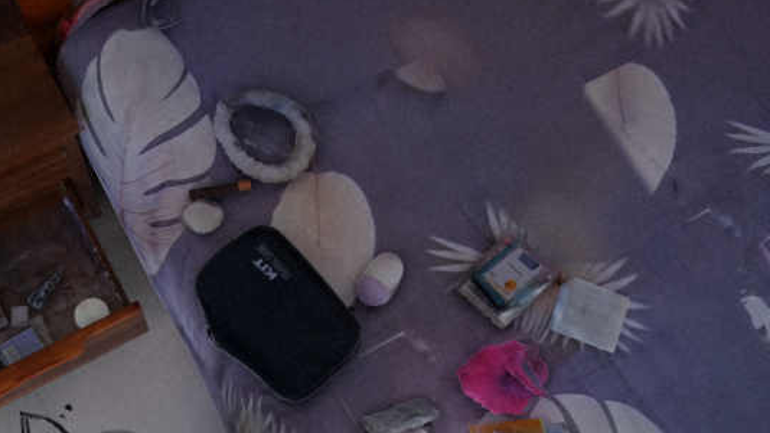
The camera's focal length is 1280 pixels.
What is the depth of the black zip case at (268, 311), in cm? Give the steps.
Real size ~ 27.0 cm
Opposite edges: (214, 254), (332, 377)
Apparent size = sqrt((332 - 214)**2 + (377 - 254)**2) = 170 px
Distance = focal length * real size / apparent size = 1280 * 27.0 / 170 = 203.3 cm
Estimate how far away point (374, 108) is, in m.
2.208
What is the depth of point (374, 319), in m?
2.083
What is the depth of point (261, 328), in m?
2.004
